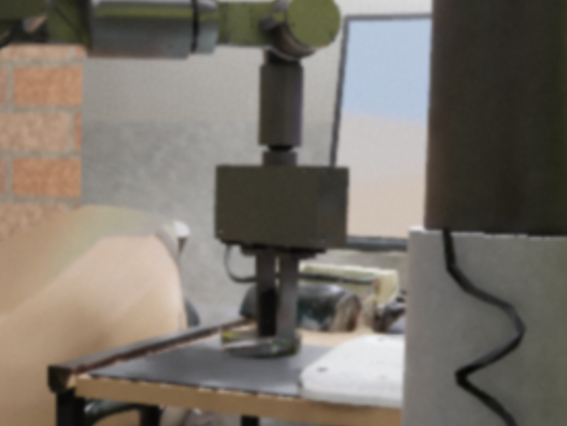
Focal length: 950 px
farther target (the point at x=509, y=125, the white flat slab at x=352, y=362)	white flat slab at x=352, y=362
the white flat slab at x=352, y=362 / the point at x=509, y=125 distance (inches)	13
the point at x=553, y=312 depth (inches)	21
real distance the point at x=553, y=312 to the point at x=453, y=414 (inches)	3
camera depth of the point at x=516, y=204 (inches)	22
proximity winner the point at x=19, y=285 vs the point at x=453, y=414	point at x=453, y=414
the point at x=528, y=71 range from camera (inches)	22
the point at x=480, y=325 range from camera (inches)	22
